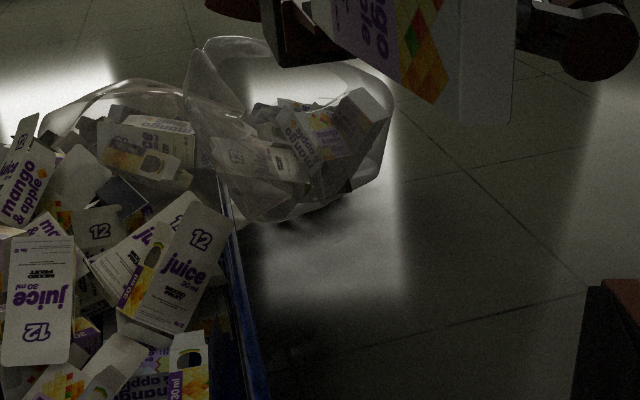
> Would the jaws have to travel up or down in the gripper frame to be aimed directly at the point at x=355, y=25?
The gripper should go up.
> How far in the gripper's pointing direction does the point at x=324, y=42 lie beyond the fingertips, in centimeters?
I'd say 27.6 centimeters.
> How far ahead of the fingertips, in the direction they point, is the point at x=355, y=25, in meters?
Roughly 0.148 meters.
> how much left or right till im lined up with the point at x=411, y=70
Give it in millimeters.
Something like 29 millimeters to the right.
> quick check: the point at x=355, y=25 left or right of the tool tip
Hmm, right.
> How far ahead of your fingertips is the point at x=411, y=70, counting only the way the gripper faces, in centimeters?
10.9 centimeters ahead.
